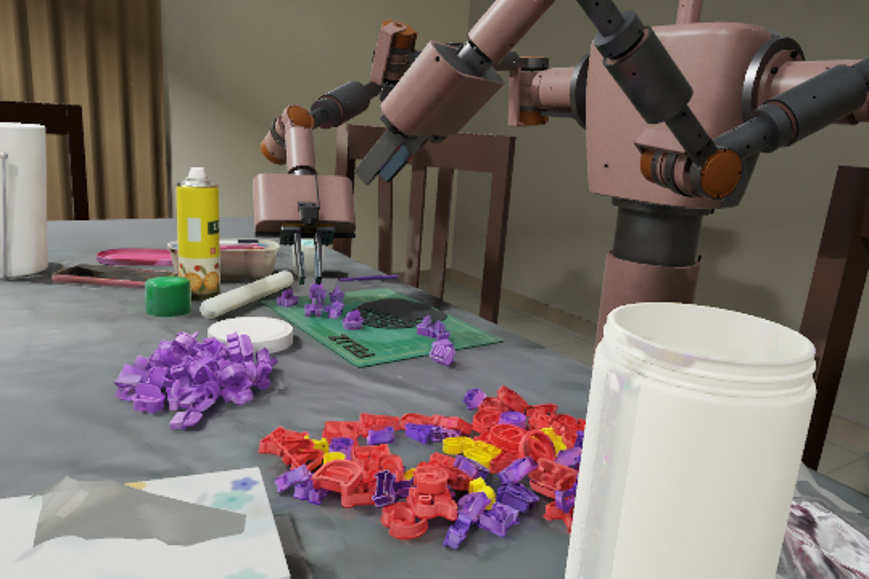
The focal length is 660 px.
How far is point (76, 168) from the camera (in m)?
1.599
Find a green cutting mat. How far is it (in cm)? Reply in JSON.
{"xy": [372, 340], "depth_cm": 84.9}
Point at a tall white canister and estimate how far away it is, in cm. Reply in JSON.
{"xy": [673, 407], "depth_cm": 28.1}
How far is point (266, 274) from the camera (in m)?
1.132
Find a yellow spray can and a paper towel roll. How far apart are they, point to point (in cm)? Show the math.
Yellow spray can: at (193, 206), depth ≈ 93.8 cm
Paper towel roll: at (28, 203), depth ≈ 101.9 cm
Offset across the image ≈ 28.5 cm
Depth offset = 101.9 − 93.8 = 8.1 cm
Distance = √(offset across the image² + depth offset²) = √(28.5² + 8.1²) = 29.6 cm
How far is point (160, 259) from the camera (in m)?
1.166
